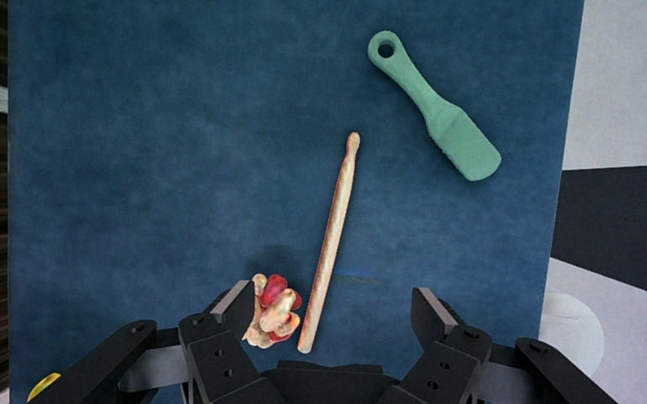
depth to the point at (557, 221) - 0.416 m.
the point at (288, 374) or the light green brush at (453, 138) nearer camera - The point at (288, 374).
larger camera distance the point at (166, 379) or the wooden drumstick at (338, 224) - The wooden drumstick at (338, 224).
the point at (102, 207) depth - 0.298 m.
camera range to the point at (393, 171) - 0.275 m.
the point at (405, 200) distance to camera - 0.276 m.
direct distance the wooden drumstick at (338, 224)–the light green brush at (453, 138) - 0.137 m.
